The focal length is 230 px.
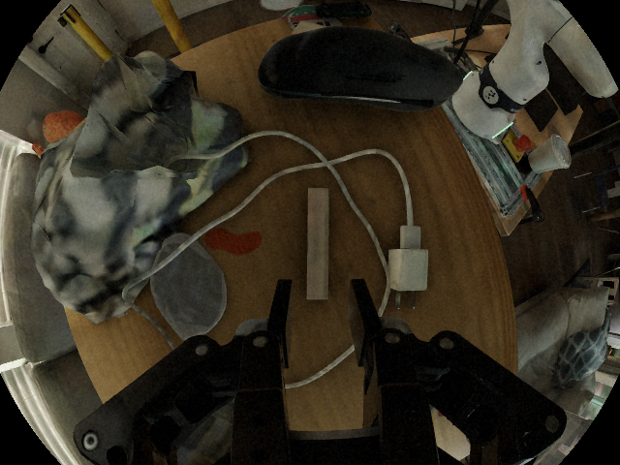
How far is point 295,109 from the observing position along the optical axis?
18.9cm

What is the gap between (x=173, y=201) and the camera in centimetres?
15.5

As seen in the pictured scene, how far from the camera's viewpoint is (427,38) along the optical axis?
0.496 m

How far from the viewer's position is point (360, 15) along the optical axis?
19.4 cm

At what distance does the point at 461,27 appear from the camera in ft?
1.696

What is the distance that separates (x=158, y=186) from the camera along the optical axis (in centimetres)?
13.7

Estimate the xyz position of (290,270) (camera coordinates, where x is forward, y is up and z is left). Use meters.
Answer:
(0.175, -0.029, 0.015)

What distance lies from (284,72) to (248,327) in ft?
0.527

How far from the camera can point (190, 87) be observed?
134 mm

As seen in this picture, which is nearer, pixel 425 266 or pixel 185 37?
pixel 425 266

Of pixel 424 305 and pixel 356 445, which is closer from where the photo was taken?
pixel 356 445

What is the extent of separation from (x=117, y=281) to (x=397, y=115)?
0.947 ft

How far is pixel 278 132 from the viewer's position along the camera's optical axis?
17.3 centimetres

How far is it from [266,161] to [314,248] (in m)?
0.084

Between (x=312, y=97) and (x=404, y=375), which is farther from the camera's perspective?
(x=312, y=97)

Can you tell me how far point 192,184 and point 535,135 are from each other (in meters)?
0.933

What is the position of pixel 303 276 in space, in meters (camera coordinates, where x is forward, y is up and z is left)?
(0.175, -0.033, 0.005)
